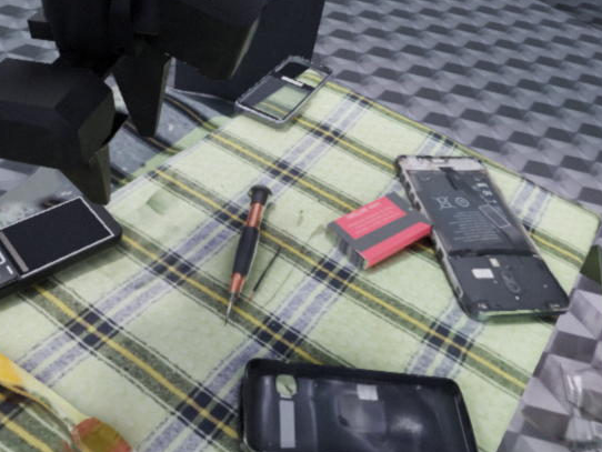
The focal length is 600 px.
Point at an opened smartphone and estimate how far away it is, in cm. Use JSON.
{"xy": [468, 238], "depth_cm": 44.7}
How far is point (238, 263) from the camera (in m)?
0.40
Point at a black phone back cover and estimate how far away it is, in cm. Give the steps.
Position in the image: (280, 401)
Endpoints: (244, 407), (471, 425)
Size in pixels = √((471 - 244)² + (425 - 407)²) = 228 px
Actual size ≈ 12.7 cm
Distance = focal length × actual size / size in pixels = 600 × 12.7 / 228 = 33.4 cm
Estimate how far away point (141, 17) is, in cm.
27.6
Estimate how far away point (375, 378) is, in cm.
35.1
